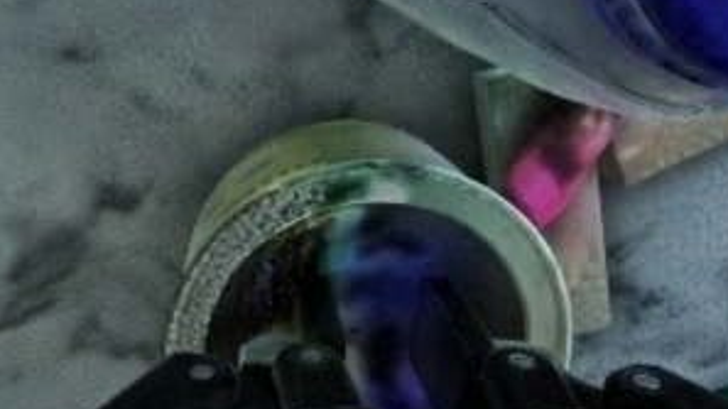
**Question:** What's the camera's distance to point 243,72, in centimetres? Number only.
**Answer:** 19.9

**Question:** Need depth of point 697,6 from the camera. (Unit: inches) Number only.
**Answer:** 2.8

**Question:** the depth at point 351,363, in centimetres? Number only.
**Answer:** 17.8

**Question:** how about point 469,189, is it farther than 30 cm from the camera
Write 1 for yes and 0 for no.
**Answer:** 0

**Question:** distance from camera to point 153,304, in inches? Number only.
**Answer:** 8.4

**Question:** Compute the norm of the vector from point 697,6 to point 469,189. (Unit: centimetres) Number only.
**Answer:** 8.6

